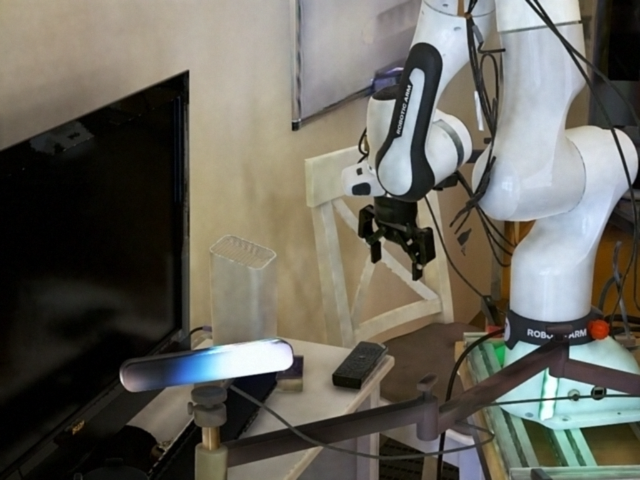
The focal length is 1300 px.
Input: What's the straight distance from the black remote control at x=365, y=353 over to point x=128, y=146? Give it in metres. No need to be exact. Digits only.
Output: 0.6
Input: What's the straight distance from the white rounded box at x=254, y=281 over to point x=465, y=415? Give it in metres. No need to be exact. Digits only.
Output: 0.9
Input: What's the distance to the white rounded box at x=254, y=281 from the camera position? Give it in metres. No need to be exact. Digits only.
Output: 2.3
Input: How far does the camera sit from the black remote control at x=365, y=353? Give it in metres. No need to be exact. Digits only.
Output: 2.4
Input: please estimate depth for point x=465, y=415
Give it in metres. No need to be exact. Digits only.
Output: 1.5
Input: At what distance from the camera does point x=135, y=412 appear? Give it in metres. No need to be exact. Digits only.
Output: 2.1
